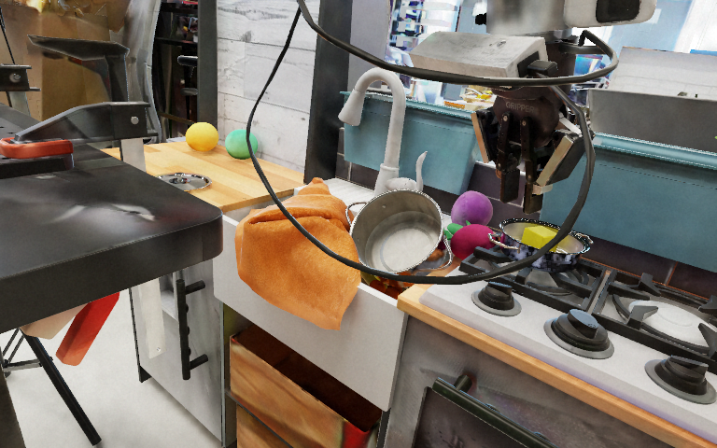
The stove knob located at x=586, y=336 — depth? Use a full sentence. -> The image puts the stove knob located at x=586, y=336 at a depth of 14.6 inches.
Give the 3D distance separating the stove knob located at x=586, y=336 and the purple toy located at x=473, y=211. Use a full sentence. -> distance from the stove knob located at x=586, y=336 to the purple toy located at x=473, y=211 is roughly 10.5 inches
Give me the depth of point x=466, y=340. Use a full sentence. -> The distance from the camera to point x=466, y=340 is 16.1 inches.
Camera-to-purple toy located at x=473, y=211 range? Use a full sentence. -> The purple toy located at x=473, y=211 lies at roughly 23.8 inches from the camera.
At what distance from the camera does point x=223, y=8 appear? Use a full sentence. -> Point x=223, y=8 sits 34.4 inches from the camera.
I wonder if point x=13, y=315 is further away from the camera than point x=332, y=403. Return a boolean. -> False
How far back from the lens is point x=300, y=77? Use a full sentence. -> The distance between the lens and point x=300, y=77 is 31.1 inches.
